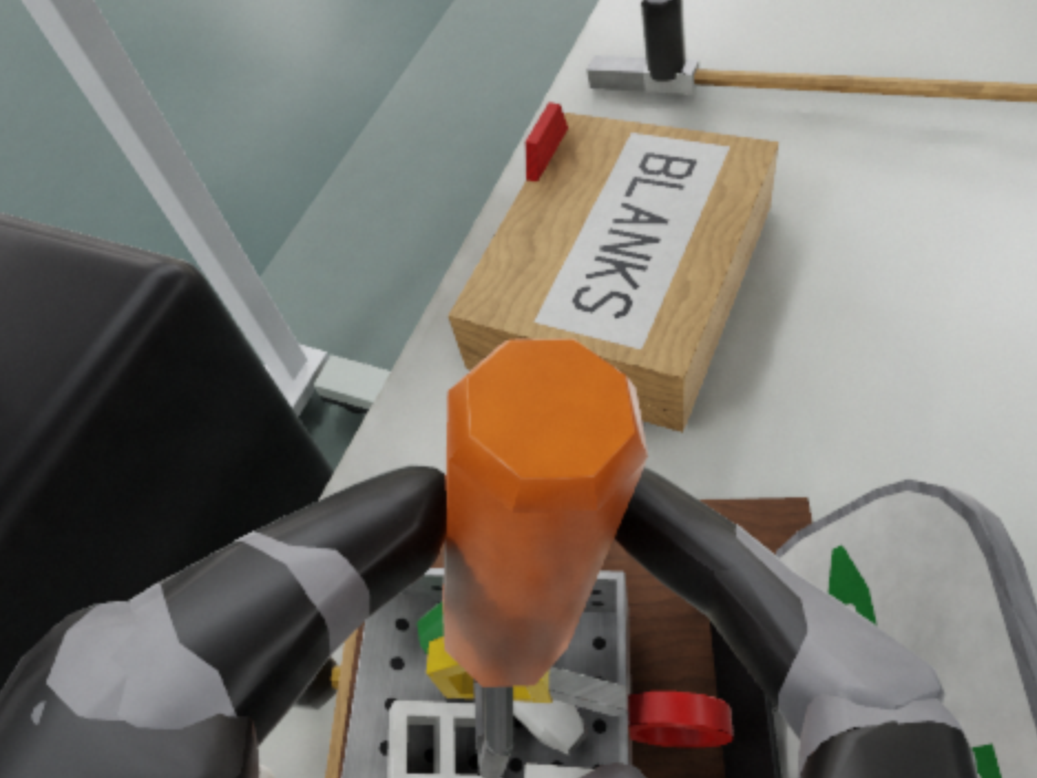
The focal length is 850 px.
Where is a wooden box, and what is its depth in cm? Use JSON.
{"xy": [668, 277], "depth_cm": 39.5}
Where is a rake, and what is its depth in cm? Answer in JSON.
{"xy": [660, 23], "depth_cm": 49.0}
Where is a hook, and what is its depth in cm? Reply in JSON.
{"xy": [536, 476], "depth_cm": 8.8}
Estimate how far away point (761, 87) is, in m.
0.502
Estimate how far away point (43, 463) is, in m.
0.491
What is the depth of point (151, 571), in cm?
58.6
